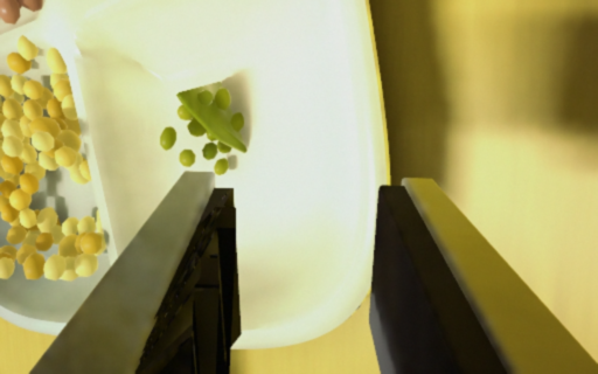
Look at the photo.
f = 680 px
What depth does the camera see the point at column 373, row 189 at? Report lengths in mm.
Around 120 mm

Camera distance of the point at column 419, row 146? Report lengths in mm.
Around 137 mm

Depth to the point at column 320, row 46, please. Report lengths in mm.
Around 141 mm

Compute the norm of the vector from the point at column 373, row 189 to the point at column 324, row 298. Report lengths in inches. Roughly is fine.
Around 1 in

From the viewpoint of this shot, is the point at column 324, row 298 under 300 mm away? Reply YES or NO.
YES

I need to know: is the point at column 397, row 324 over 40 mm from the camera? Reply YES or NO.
YES

